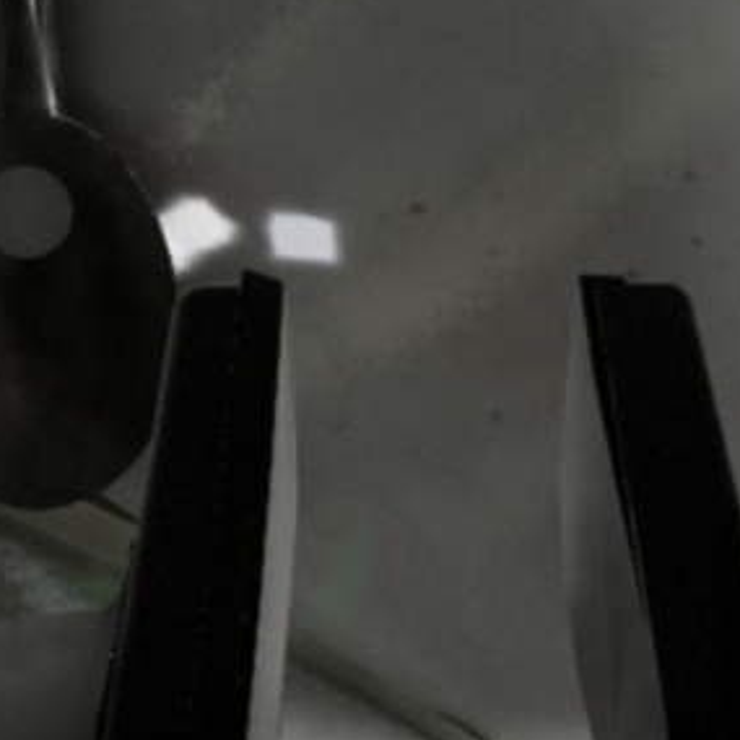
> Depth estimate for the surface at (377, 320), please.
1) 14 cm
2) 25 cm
2) 25 cm
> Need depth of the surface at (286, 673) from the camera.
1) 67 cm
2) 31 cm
2) 31 cm
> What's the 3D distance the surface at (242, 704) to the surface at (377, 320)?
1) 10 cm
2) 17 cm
2) 17 cm
